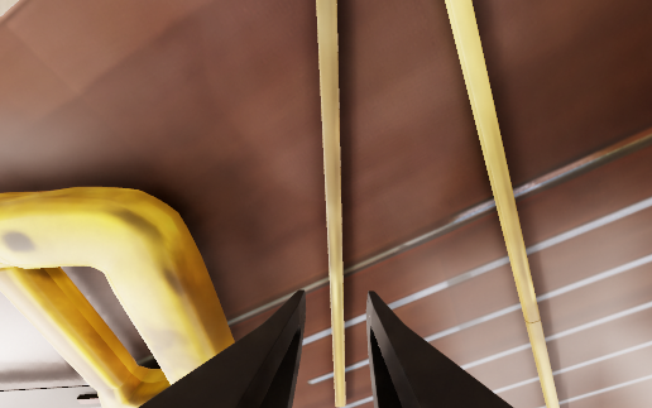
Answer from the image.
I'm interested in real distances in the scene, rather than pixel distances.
Straight-line distance, the spot at pixel (434, 166) to the spot at pixel (536, 384): 17.3cm.
From where the picture was taken, the spot at pixel (452, 313) is about 13.2cm away.
The spot at pixel (536, 384) sits 14.7cm from the camera.
The estimated depth of the spot at pixel (14, 120) from the camera is 11.6cm.
From where the picture was taken, the spot at pixel (177, 351) is about 12.0cm away.
The camera is separated from the spot at pixel (340, 52) by 9.6cm.
The camera depth at the spot at pixel (434, 166) is 10.6cm.
